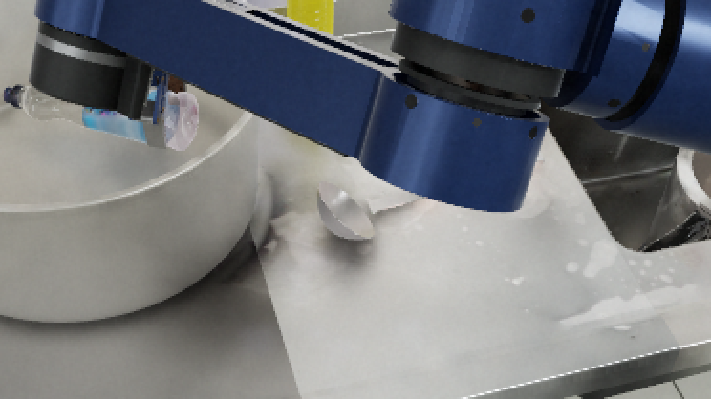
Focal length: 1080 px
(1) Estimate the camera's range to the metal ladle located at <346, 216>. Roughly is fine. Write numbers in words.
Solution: Forty-eight inches.
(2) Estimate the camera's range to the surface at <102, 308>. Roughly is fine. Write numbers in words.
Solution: Forty-three inches.
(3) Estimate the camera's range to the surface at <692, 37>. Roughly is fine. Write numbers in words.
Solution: Nineteen inches.
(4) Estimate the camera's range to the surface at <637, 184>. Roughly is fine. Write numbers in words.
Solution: Sixty-eight inches.
